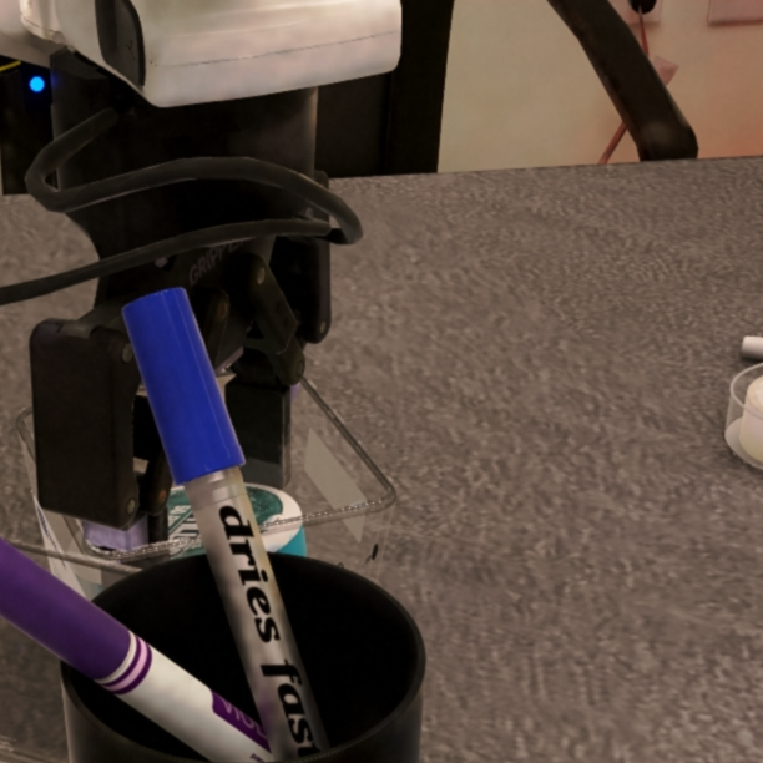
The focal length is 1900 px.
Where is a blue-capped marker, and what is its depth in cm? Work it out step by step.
Pixel: (227, 518)
Endpoints: (229, 624), (283, 606)
Span in the image = sqrt((283 - 229)**2 + (624 - 606)**2) = 57 px
Actual span ~ 1.4 cm
Distance from the camera = focal length * actual span / span in the image = 1900 * 1.4 / 57 = 46.7 cm
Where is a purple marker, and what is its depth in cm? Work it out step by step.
Pixel: (198, 723)
Endpoints: (173, 735), (207, 687)
Span in the image = sqrt((207 - 173)**2 + (735 - 687)**2) = 59 px
Actual span ~ 1.4 cm
Distance from the camera = focal length * actual span / span in the image = 1900 * 1.4 / 59 = 45.1 cm
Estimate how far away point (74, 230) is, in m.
0.943
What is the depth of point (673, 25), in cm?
212.9
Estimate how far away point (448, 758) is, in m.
0.602
